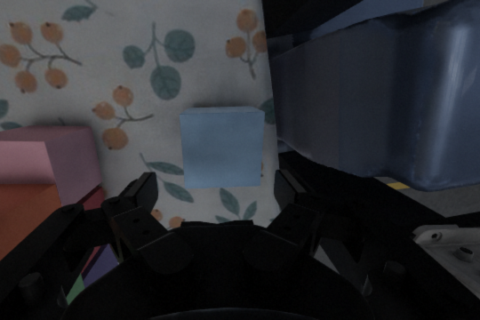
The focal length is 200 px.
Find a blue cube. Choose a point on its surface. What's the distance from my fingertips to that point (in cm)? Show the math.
Where the fingertips would meet: pixel (216, 179), depth: about 15.3 cm
Blue cube: pixel (208, 161), depth: about 18.1 cm
Forward = object depth - fingertip depth = 18.1 - 15.3 = 2.8 cm
Right of the fingertips: about -0.8 cm
Down from the fingertips: about -1.4 cm
Straight-line distance = sqrt(forward^2 + right^2 + down^2) = sqrt(2.8^2 + (-0.8)^2 + (-1.4)^2) = 3.2 cm
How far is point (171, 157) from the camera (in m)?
0.251
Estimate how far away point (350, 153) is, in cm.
35.2
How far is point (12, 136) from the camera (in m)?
0.181
